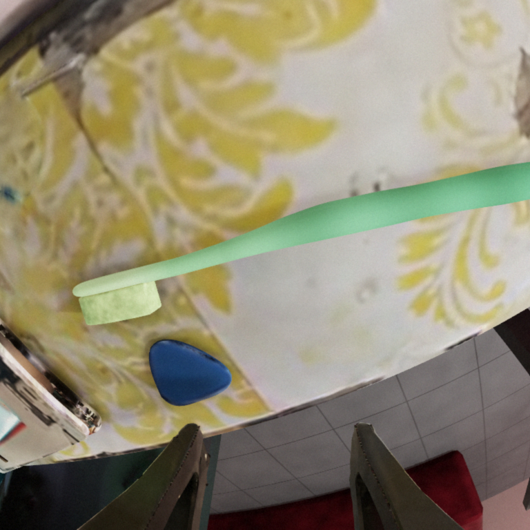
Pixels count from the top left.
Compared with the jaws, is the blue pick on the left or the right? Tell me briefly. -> Easy: left.
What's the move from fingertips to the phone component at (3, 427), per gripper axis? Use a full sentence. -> The move is 0.149 metres left, 0.051 metres down and 0.014 metres forward.
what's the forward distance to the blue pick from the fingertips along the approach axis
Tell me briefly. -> Still 0.029 metres.
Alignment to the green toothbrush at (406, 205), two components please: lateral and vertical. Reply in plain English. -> Needs 0.031 metres right and 0.066 metres up to point at the green toothbrush.
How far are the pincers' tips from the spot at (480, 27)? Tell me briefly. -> Around 0.136 metres, I'd say.
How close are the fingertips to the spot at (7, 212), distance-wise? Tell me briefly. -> Close to 0.119 metres.
